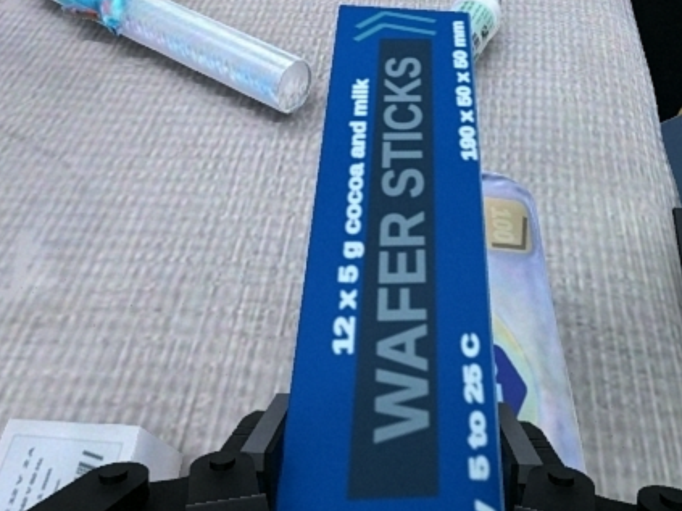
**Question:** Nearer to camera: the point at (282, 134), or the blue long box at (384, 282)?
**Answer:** Closer: the blue long box at (384, 282)

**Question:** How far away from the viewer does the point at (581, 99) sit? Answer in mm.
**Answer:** About 409 millimeters from the camera.

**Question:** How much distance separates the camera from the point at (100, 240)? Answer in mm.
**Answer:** 373 millimeters.

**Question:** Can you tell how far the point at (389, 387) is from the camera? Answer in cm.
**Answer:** Its depth is about 12.8 centimeters.

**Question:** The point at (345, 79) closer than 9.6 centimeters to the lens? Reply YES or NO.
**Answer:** NO

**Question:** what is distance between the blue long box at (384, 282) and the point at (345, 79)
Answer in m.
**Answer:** Around 0.079 meters, point to point.

